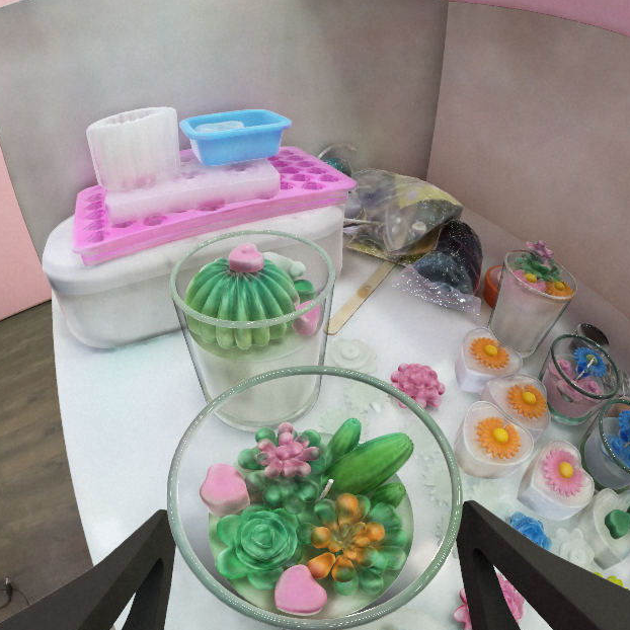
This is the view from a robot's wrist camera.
From the lens, the heart candle @ (x=487, y=457) is about 18.4 centimeters away.
Comparing how far point (x=357, y=437) and the translucent rectangular silicone mold @ (x=198, y=189) are from the camera, the farther is the translucent rectangular silicone mold @ (x=198, y=189).
Along the camera's viewing axis, point (x=286, y=598) is 9.2 centimeters out.
Of point (x=413, y=168) and point (x=314, y=194), the camera is farther from point (x=413, y=168).
